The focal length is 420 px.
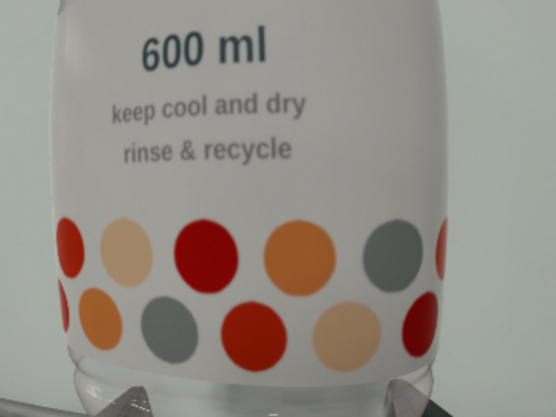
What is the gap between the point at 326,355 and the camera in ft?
0.143

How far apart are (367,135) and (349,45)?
0.010 meters

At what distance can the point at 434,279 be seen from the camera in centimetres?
4.8

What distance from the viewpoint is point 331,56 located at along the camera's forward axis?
4.3cm

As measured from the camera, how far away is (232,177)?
0.143 feet

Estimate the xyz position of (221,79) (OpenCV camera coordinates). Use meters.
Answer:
(-0.006, -0.014, 0.043)

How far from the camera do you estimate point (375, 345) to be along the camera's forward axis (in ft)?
0.146

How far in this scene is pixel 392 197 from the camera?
0.145ft

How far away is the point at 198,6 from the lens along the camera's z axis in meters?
0.044

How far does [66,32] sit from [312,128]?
36 millimetres

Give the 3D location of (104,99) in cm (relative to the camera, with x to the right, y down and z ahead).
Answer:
(-2.0, -1.3, 4.7)

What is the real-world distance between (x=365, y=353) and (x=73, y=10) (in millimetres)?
57

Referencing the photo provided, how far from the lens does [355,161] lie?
43 millimetres

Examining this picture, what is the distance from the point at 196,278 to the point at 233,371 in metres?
0.011

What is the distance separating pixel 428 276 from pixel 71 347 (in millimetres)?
48

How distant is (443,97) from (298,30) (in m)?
0.019

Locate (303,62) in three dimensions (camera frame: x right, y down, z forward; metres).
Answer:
(0.003, -0.015, 0.043)

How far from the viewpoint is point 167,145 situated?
4.4cm
